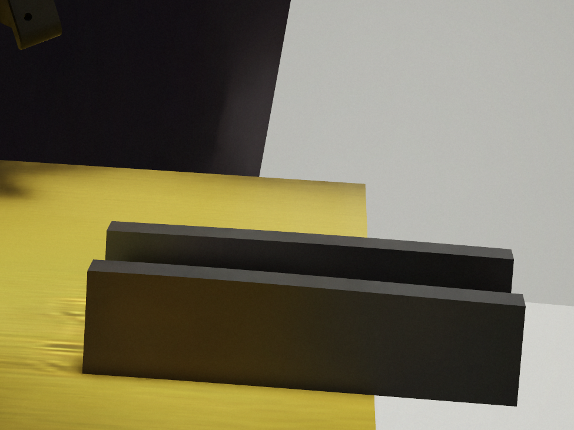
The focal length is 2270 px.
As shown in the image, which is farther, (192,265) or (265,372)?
(192,265)

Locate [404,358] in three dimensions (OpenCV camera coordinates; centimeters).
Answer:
(2.6, 3.2, 51.0)

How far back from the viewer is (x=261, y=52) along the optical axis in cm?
143.6

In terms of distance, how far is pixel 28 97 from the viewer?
1.370m

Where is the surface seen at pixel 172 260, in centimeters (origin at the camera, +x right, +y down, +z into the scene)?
(-2.8, 1.1, 55.2)

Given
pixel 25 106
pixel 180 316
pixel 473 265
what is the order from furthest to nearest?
pixel 25 106 > pixel 473 265 > pixel 180 316

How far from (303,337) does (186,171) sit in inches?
36.92

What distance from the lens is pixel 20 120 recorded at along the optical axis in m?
1.367

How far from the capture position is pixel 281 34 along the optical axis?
1436 mm

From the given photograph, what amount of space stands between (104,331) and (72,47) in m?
0.897

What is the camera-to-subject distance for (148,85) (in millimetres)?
1428

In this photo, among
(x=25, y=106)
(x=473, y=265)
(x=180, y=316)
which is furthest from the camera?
(x=25, y=106)

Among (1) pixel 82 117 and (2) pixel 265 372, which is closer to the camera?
(2) pixel 265 372

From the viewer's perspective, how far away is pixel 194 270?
515mm

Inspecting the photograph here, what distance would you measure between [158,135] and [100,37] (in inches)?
2.91

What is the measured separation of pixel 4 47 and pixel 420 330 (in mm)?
877

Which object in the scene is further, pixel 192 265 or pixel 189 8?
pixel 189 8

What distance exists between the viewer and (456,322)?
50.8 cm

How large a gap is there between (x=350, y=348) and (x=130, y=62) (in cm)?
92.7

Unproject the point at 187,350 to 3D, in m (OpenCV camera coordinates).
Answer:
(-0.023, 0.031, 0.513)

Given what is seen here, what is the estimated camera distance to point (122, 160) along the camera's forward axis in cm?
143.3

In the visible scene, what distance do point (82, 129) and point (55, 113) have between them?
1.07 inches

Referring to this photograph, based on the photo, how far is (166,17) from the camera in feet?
4.667
